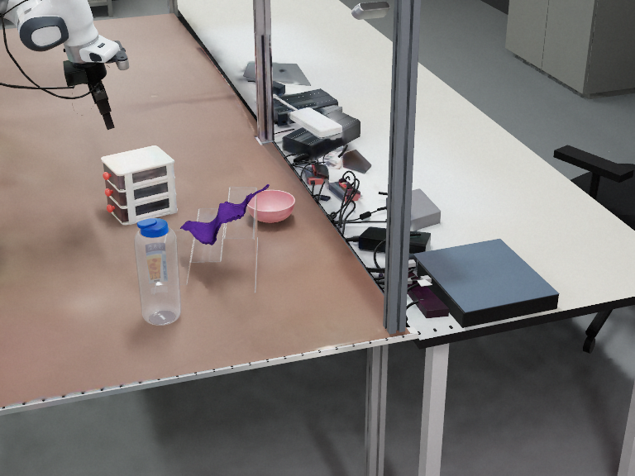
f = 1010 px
please estimate depth for the white router near (319, 123)
Say it as you would aloud.
Answer:
Three hundred twenty-one centimetres
how far is it the translucent bottle near (165, 289) to the white router near (319, 123)
Say it as you would aloud.
Answer:
One hundred thirteen centimetres
Find the distance between the translucent bottle near (165, 289) and the camera. Say it as you would aloud.
Answer:
Two hundred twenty-five centimetres
